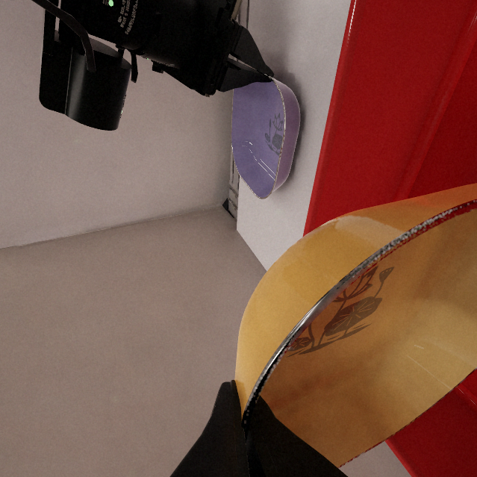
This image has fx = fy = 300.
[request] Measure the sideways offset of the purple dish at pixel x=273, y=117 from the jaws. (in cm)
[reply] right by 7.8 centimetres
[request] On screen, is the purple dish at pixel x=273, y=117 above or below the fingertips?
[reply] above
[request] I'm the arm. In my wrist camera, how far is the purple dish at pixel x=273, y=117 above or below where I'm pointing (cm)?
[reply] up by 23.8 centimetres
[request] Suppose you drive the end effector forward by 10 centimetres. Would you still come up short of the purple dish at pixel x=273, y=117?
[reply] yes
